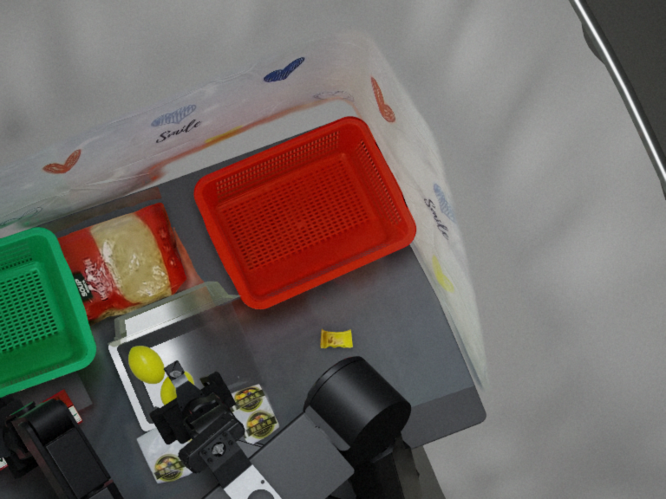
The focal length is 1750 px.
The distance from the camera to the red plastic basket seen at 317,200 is three hundred seventeen centimetres.
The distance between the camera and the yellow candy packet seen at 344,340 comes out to three hundred twelve centimetres.
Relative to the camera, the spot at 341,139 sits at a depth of three hundred fifteen centimetres.
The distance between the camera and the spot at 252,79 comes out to two hundred eighty-six centimetres.
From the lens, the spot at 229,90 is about two hundred eighty-five centimetres away.
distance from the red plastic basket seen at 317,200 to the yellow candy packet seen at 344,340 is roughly twenty-six centimetres
